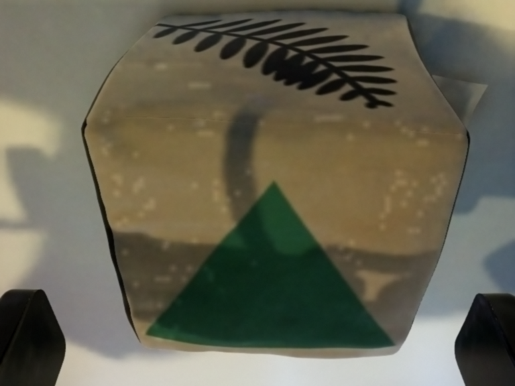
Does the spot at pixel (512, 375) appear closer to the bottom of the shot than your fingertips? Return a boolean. True.
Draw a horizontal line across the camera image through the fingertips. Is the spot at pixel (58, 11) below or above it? The spot at pixel (58, 11) appears above the fingertips in the camera image.
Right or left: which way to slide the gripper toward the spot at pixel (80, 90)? Easy: left.
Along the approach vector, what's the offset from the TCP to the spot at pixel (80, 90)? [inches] The spot at pixel (80, 90): 3.2 inches.
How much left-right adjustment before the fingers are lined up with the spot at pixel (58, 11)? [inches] Just about 2.6 inches left.
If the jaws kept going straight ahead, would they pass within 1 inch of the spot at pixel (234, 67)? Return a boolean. False
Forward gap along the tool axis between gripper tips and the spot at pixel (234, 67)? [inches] The spot at pixel (234, 67): 0.9 inches.
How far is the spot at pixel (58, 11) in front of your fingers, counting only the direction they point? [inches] Close to 3.2 inches.
